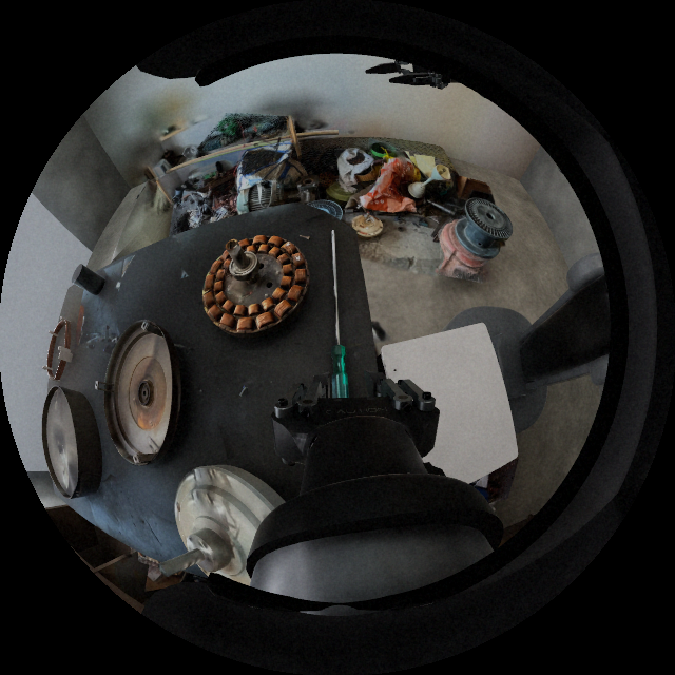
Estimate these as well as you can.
[request] depth of the round metal container at 83,413
(in centimeters) Roughly is fine. Don't use digits.
[reply] twenty-two centimetres
[request] distance camera pixel 311,547
(in centimeters) Roughly is fine. Don't use digits.
[reply] three centimetres
[request] What's the as-the-crow-flies distance from the large copper stator at 275,286 to the round metal container at 83,413 (centimeters)? Roughly is fine. Don't use digits.
[reply] forty-three centimetres
[request] Say the depth of the round metal cover at 133,399. (in centimeters) Roughly is fine. Don't use digits.
[reply] twenty-six centimetres
